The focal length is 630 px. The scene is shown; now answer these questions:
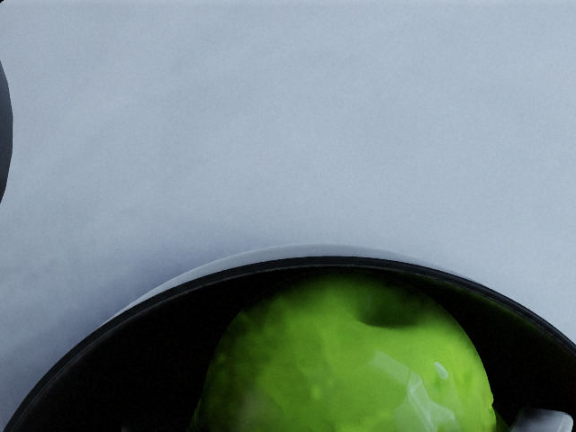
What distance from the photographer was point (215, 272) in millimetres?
134

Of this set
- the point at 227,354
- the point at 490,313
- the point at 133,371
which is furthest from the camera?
the point at 133,371

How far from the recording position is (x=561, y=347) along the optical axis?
14.3cm

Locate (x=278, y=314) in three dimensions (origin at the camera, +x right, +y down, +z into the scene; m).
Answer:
(-0.002, 0.023, 0.145)

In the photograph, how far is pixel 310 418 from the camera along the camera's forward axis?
0.128 meters

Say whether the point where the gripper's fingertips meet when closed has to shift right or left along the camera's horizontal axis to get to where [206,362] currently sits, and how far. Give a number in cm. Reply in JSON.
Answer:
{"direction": "left", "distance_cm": 4.1}

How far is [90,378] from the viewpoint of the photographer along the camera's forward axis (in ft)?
0.584

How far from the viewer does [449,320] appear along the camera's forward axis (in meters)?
0.152

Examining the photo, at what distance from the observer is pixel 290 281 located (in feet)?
0.521

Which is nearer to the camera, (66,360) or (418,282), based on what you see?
(66,360)

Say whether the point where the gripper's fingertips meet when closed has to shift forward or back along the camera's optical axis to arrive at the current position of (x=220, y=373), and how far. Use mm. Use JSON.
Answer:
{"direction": "back", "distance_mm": 35}

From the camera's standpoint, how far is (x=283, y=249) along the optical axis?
0.146 metres

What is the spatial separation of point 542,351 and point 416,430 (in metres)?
0.056

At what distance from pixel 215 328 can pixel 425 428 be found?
9.0cm

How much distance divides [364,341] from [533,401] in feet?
0.275

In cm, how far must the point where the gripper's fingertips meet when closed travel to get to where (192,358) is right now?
5.2

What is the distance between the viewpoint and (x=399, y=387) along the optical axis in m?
0.130

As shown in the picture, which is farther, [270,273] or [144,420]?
[270,273]

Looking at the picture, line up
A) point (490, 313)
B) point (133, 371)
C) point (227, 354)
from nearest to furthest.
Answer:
point (227, 354) < point (490, 313) < point (133, 371)

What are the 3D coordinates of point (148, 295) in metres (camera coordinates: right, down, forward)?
(-0.031, 0.018, 0.141)

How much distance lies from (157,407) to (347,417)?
0.100 metres

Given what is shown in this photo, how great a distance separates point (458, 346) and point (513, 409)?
2.3 centimetres

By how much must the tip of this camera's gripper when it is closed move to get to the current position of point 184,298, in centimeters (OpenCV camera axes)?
(-4.5, -2.9, 0.0)

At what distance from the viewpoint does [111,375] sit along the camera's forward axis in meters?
0.188

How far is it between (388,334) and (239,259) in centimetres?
3.7

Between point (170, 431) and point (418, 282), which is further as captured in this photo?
point (418, 282)

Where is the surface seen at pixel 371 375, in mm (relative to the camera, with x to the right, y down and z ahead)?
(17, 33, 130)
